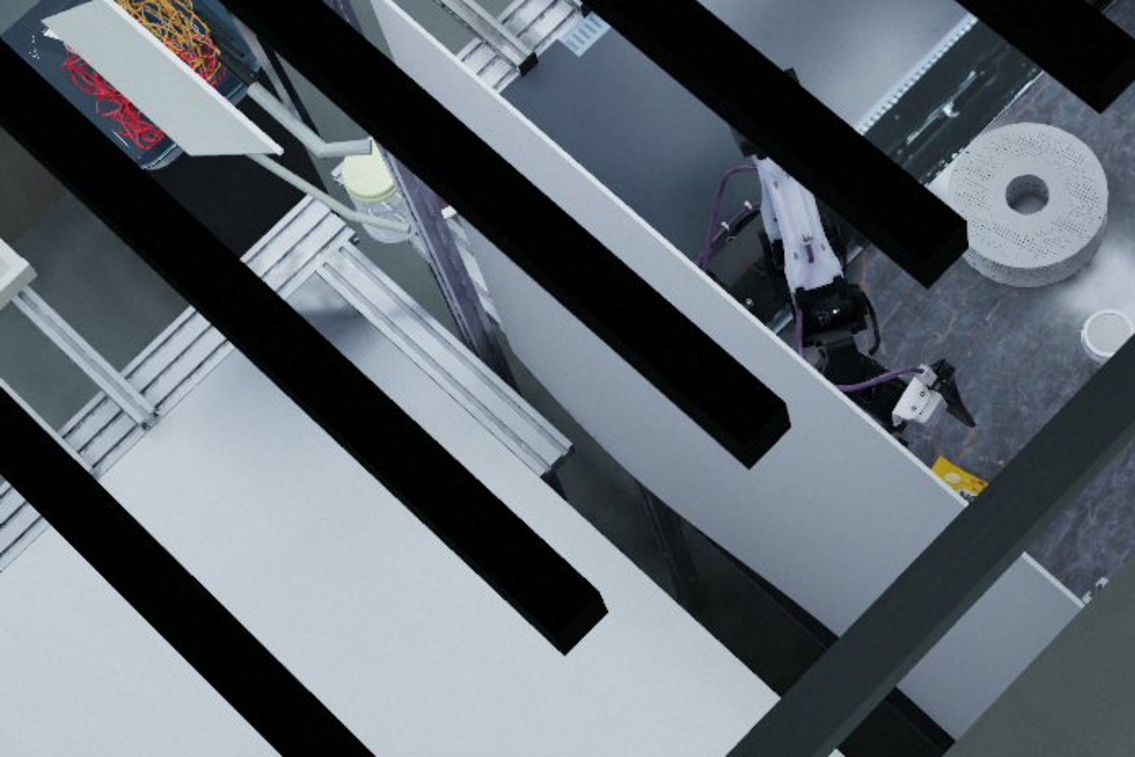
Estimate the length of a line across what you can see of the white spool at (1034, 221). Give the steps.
Real span ≈ 20.9 cm
Endpoints: (1008, 125), (1052, 283)
Apparent span = √((1052 − 1008)² + (283 − 125)²) = 164 px
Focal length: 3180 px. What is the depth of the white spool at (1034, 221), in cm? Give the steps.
Depth = focal length × real span / apparent span = 3180 × 20.9 / 164 = 405.3 cm
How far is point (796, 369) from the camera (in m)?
3.061
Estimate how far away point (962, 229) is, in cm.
186.1
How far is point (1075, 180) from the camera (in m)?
4.006
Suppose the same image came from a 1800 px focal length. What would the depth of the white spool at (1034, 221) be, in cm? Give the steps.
Depth = focal length × real span / apparent span = 1800 × 20.9 / 164 = 229.4 cm
